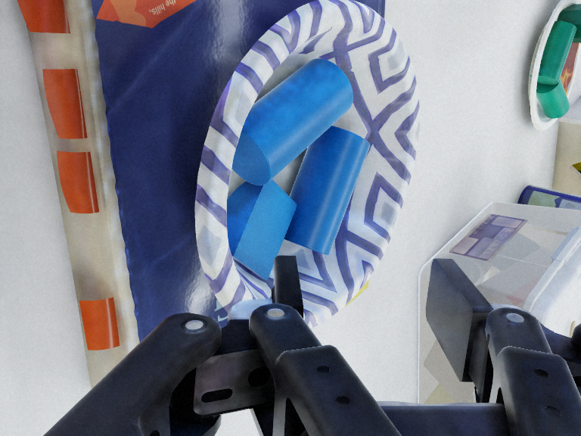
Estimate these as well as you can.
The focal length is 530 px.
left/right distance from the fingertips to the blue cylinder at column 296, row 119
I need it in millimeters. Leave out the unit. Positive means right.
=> -18
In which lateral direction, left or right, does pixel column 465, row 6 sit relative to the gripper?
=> right
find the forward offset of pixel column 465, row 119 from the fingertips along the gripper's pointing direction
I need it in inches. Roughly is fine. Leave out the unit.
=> 14
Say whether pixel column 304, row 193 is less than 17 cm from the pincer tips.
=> Yes.
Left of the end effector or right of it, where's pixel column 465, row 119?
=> right
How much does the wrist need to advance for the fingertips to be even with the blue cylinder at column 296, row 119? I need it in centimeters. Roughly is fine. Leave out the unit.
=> 6
